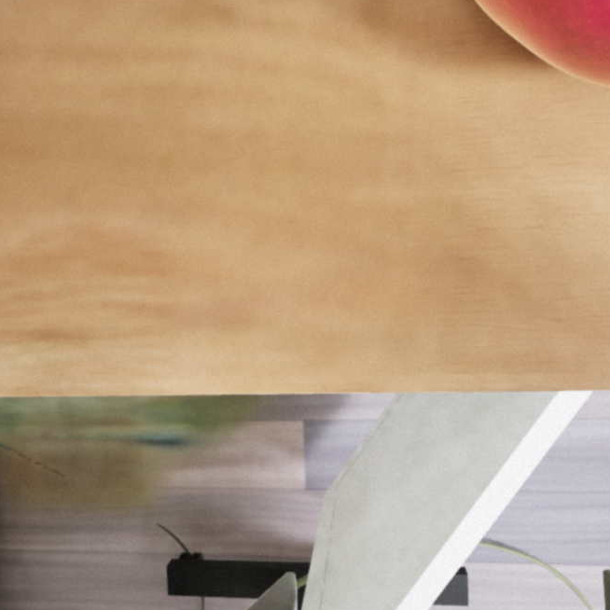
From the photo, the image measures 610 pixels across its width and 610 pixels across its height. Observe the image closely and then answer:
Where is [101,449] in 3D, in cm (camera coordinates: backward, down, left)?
(-113.1, 32.3, 45.7)

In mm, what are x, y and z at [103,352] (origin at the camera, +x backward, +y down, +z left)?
(-128, 12, 51)

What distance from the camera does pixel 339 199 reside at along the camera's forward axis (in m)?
0.120

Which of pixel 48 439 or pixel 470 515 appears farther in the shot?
pixel 48 439

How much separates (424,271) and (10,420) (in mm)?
1281

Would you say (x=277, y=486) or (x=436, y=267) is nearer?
(x=436, y=267)

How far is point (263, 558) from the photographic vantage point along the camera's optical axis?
109.3cm

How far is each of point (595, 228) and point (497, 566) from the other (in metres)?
1.128

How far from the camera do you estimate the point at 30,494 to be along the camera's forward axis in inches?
45.46

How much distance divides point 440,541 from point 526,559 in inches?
32.17

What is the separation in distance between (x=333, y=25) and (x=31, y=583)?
141.1 centimetres

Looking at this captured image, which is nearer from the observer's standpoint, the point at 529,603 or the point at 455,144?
the point at 455,144

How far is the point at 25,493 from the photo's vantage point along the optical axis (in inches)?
45.51

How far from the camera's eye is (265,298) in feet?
0.402

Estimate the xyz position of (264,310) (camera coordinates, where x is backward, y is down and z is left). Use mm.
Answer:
(-123, 1, 10)

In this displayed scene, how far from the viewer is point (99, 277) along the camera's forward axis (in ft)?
0.419

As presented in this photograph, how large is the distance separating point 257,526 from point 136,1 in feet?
3.669

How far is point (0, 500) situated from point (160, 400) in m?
0.456

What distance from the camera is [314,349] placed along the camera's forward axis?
122mm

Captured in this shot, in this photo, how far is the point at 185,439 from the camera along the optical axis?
110.7 cm

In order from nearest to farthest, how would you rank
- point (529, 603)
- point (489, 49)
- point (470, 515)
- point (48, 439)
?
point (489, 49) < point (470, 515) < point (529, 603) < point (48, 439)

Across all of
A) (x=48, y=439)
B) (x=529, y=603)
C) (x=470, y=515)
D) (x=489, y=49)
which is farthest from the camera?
(x=48, y=439)

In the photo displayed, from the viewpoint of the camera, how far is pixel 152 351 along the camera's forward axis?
126mm
